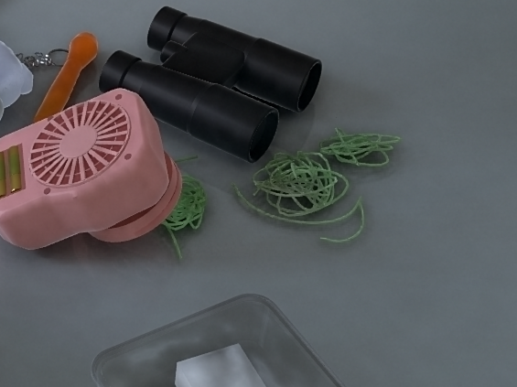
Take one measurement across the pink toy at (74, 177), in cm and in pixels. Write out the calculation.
Physical span ≈ 8.3 cm
Opposite edges: (48, 117), (103, 240)
Span in pixels = sqrt((103 - 48)^2 + (240 - 117)^2) = 135 px
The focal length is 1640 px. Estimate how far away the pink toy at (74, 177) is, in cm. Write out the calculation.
Distance = focal length * physical span / span in pixels = 1640 * 8.3 / 135 = 100.8 cm
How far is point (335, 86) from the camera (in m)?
1.153
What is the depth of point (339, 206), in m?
1.054
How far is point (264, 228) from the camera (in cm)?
103.4
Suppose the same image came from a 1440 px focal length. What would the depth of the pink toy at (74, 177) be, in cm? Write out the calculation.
Distance = focal length * physical span / span in pixels = 1440 * 8.3 / 135 = 88.5 cm
